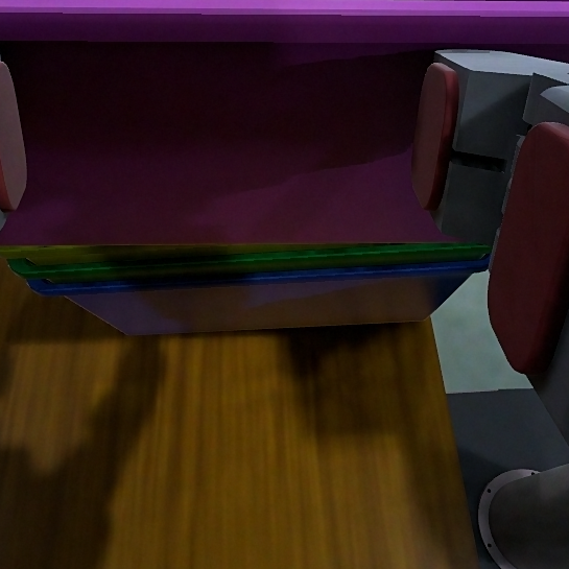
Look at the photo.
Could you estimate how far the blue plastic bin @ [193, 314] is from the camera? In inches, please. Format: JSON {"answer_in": 17.4}
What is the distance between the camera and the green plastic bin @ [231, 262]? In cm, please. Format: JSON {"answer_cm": 34.0}
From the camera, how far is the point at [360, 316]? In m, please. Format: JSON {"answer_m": 0.474}
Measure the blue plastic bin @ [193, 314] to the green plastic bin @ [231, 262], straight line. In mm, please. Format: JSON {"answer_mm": 118}
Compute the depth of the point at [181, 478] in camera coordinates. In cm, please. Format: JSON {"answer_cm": 44.4}
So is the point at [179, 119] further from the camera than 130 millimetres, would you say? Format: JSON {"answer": true}
